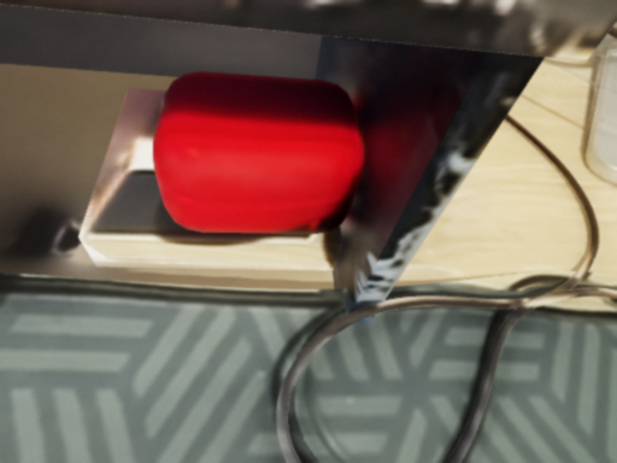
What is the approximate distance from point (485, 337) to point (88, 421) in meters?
0.13

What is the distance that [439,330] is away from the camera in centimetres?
14.4

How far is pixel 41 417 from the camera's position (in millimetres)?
115

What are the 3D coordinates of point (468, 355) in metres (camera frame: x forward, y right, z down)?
(0.142, 0.057, 0.044)

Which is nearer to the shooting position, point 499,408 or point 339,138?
point 339,138

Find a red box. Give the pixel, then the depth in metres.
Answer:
(285,127), 0.110 metres

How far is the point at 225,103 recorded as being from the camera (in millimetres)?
113

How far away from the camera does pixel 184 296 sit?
12.4 cm

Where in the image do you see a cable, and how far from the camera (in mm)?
[298,363], 114 mm

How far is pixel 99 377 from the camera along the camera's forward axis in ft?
0.40

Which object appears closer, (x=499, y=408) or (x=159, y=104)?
(x=499, y=408)

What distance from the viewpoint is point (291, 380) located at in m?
0.11

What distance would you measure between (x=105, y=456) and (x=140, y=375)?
0.88 inches

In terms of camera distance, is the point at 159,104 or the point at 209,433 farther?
the point at 159,104

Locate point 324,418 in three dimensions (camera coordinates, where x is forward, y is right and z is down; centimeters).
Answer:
(12.4, 0.5, 5.9)

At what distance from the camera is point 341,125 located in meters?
0.12

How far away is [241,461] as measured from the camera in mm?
115

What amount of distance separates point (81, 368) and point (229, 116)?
89mm

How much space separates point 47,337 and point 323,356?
87 millimetres
